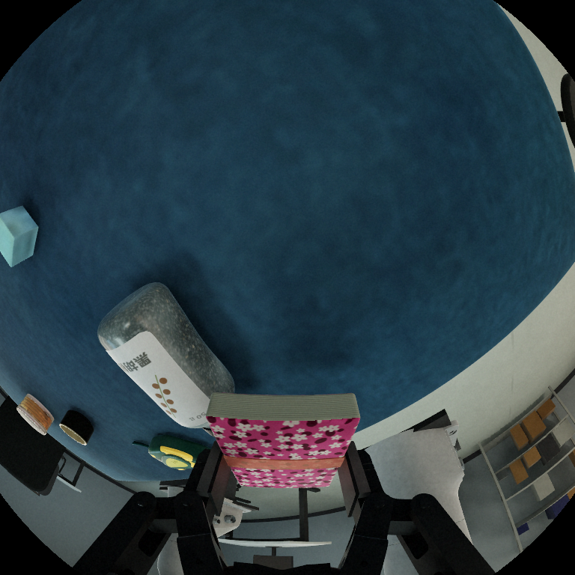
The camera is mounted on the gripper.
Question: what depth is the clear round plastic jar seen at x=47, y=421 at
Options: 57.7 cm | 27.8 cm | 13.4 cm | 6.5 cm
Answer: 27.8 cm

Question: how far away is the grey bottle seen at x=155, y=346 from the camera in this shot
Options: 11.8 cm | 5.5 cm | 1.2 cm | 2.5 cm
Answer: 11.8 cm

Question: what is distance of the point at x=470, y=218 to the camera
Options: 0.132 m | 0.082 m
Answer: 0.132 m

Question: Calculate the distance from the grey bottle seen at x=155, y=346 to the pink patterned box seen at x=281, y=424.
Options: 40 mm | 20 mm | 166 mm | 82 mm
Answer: 82 mm

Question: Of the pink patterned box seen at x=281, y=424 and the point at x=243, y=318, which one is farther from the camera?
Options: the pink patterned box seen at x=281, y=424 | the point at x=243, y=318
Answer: the point at x=243, y=318

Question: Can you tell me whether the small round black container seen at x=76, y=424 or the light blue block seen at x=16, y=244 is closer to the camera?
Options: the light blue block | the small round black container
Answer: the light blue block

